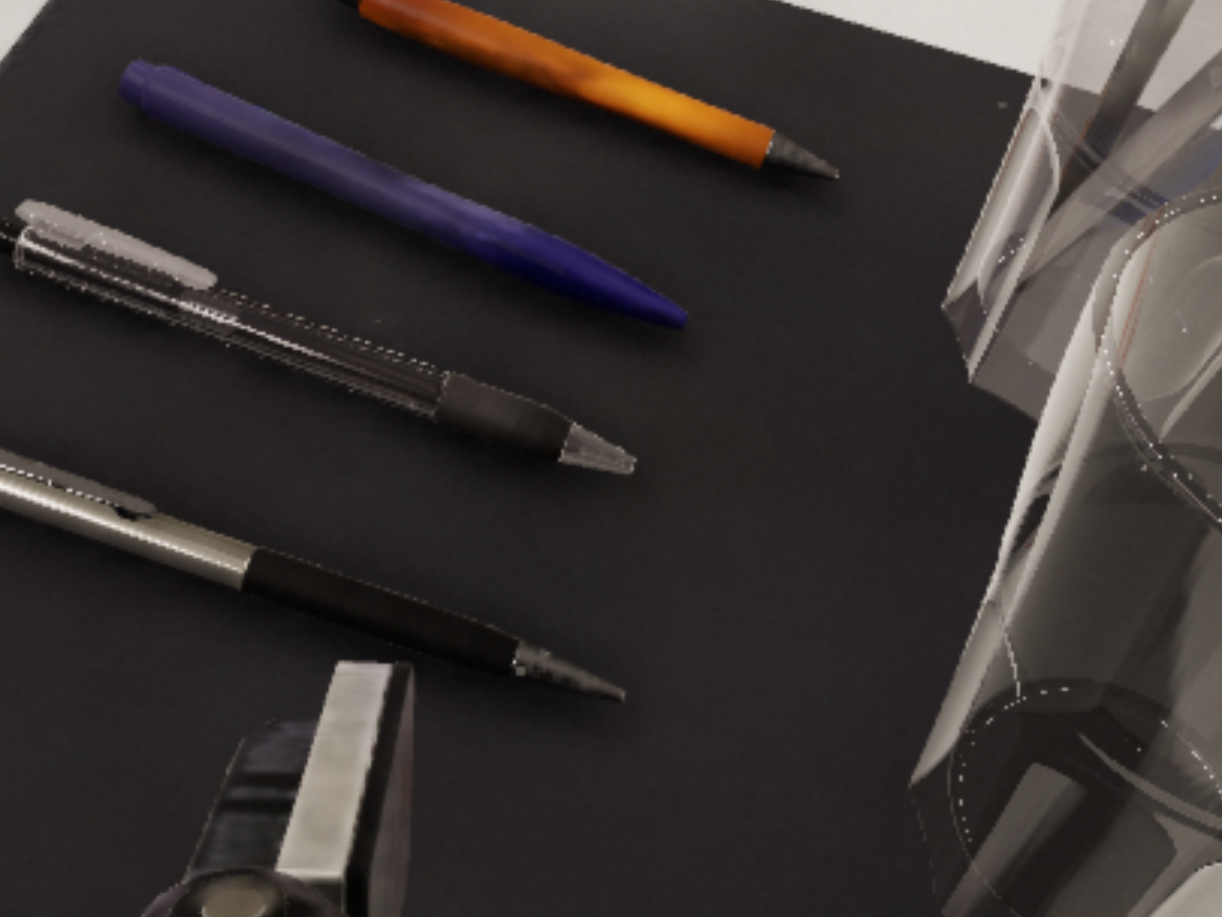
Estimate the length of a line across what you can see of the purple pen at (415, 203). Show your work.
Actual size: about 13.1 cm
Endpoints: (123, 75), (684, 322)
Apparent size = sqrt((684 - 123)^2 + (322 - 75)^2) = 613 px
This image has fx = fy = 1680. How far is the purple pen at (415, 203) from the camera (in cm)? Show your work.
Depth = focal length * actual size / apparent size = 1680 * 13.1 / 613 = 35.9 cm
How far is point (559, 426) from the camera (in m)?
0.319
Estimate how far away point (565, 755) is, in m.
0.284
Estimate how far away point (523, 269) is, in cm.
35.2
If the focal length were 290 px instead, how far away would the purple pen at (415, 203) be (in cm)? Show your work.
Depth = focal length * actual size / apparent size = 290 * 13.1 / 613 = 6.2 cm
